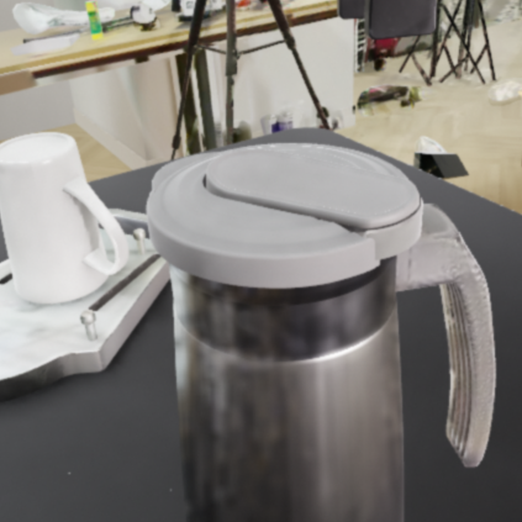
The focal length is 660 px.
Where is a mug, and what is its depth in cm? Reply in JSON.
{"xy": [67, 264], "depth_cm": 54.4}
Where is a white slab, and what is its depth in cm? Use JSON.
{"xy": [4, 352], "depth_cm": 50.4}
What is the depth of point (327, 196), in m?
0.196
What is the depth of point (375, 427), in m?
0.221
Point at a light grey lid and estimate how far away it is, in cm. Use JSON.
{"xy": [198, 199], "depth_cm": 20.6}
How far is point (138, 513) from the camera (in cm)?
38.8
